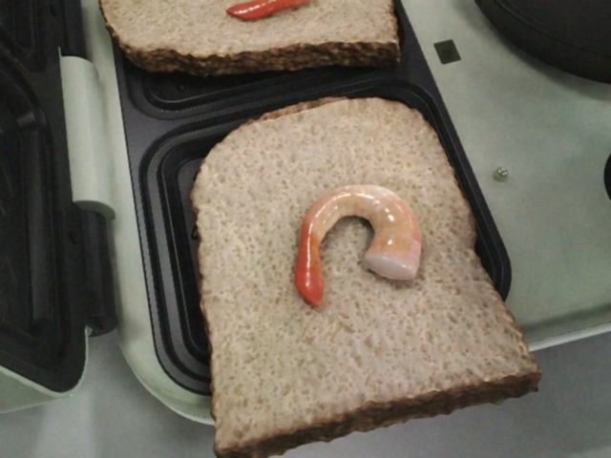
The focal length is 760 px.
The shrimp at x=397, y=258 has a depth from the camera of 0.26 meters.
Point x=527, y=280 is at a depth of 0.28 meters.
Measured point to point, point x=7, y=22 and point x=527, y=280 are 0.22 meters apart.
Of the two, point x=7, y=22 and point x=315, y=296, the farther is point x=7, y=22.
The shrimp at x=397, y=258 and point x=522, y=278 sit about 0.05 meters from each other.
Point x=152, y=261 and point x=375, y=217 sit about 0.09 meters from each other.
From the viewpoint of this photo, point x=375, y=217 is 0.27 meters away.
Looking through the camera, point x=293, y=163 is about 0.30 meters away.
